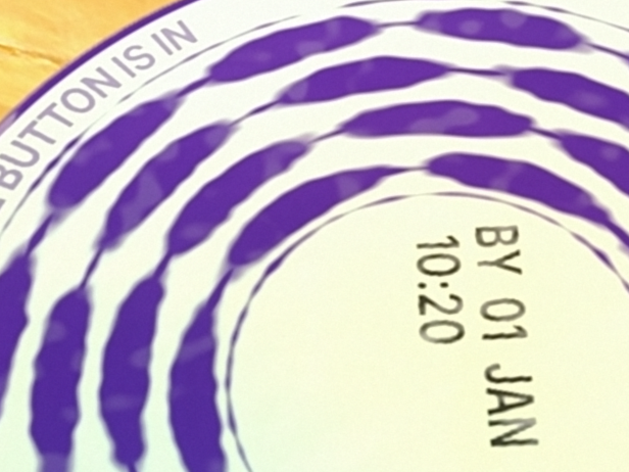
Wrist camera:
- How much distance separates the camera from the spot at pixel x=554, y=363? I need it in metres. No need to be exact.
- 0.07 metres
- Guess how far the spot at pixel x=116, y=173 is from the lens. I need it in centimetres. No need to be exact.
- 8 centimetres
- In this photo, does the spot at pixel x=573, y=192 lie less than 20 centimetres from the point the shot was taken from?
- Yes
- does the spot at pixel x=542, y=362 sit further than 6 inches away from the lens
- No
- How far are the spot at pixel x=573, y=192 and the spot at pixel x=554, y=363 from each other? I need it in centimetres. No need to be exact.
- 1 centimetre
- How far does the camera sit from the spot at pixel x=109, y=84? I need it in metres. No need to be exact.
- 0.08 metres
